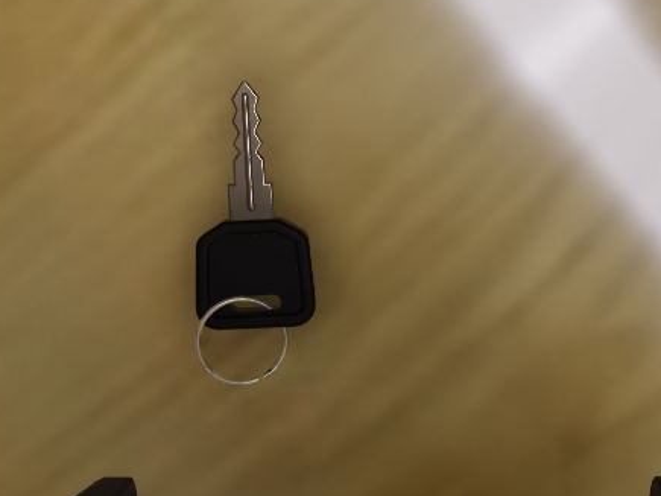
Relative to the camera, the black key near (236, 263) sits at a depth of 243 mm.
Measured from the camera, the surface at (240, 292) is 244 mm away.
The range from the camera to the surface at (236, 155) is 242 mm.
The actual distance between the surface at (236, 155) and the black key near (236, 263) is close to 19 mm.
